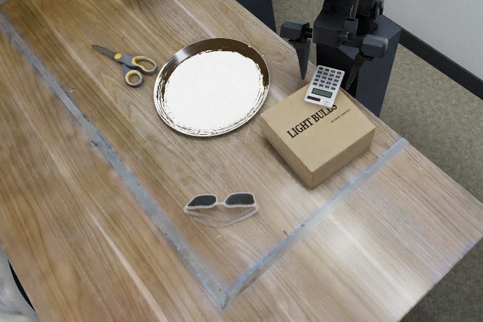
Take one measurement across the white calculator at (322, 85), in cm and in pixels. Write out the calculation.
Real size: about 5.5 cm
Opposite edges: (311, 81), (337, 91)
Size in pixels = sqrt((337 - 311)^2 + (91 - 81)^2) = 28 px
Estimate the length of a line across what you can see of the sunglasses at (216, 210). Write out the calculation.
Real size: about 14.5 cm
Opposite edges: (184, 212), (258, 208)
Size in pixels = sqrt((258 - 184)^2 + (212 - 208)^2) = 74 px
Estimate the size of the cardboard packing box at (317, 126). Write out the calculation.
Real size: about 17.2 cm
Opposite edges: (292, 93), (346, 165)
Size in pixels = sqrt((346 - 292)^2 + (165 - 93)^2) = 90 px
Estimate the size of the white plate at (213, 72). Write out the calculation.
Real size: about 26.0 cm
Opposite edges: (154, 87), (268, 87)
Size in pixels = 268 - 154 = 114 px
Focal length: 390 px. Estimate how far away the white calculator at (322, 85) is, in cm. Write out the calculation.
Distance from the camera = focal length * real size / size in pixels = 390 * 5.5 / 28 = 76.6 cm
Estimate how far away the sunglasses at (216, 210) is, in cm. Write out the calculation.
Distance from the camera = focal length * real size / size in pixels = 390 * 14.5 / 74 = 76.4 cm
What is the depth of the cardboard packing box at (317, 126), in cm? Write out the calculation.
Distance from the camera = focal length * real size / size in pixels = 390 * 17.2 / 90 = 74.5 cm
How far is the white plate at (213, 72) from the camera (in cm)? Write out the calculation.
Distance from the camera = focal length * real size / size in pixels = 390 * 26.0 / 114 = 88.9 cm
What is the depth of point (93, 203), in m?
0.783
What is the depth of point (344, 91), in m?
0.832
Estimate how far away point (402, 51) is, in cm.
191.0
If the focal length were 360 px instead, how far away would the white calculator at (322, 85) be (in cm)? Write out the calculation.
Distance from the camera = focal length * real size / size in pixels = 360 * 5.5 / 28 = 70.7 cm
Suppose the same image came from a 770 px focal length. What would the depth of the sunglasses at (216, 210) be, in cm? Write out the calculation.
Distance from the camera = focal length * real size / size in pixels = 770 * 14.5 / 74 = 150.9 cm
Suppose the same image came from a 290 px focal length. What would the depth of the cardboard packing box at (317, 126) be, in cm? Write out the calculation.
Distance from the camera = focal length * real size / size in pixels = 290 * 17.2 / 90 = 55.4 cm
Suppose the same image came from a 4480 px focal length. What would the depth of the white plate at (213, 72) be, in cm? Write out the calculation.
Distance from the camera = focal length * real size / size in pixels = 4480 * 26.0 / 114 = 1021.8 cm
